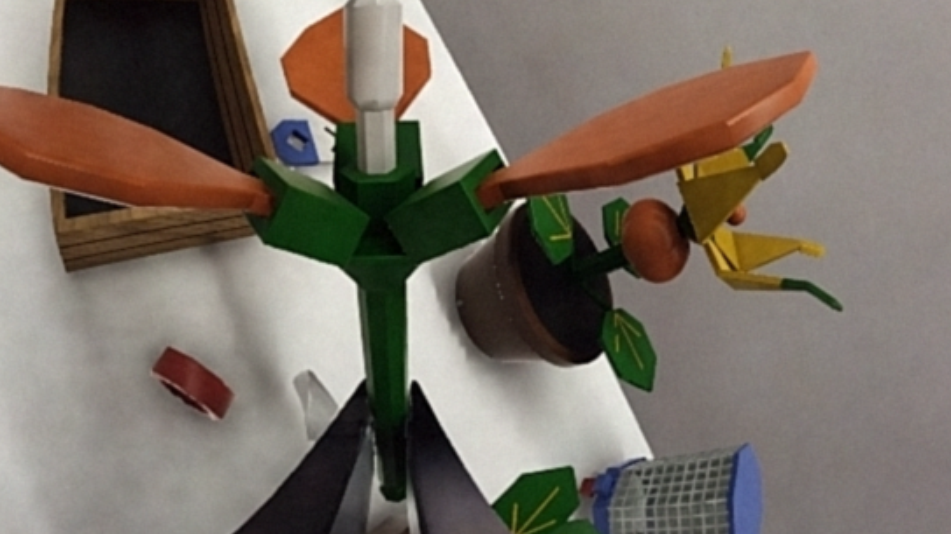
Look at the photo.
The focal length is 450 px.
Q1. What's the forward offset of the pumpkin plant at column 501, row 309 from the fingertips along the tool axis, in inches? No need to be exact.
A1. Around 3 in forward.

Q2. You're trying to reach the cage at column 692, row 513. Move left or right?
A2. It's right for the cage at column 692, row 513.

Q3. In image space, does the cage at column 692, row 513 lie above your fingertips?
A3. No.

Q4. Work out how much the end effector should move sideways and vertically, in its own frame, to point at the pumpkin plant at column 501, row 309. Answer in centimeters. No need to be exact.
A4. Move 4 cm right and 3 cm down.

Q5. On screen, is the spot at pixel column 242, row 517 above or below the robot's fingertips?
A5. The spot at pixel column 242, row 517 appears below the robot's fingertips in the image.

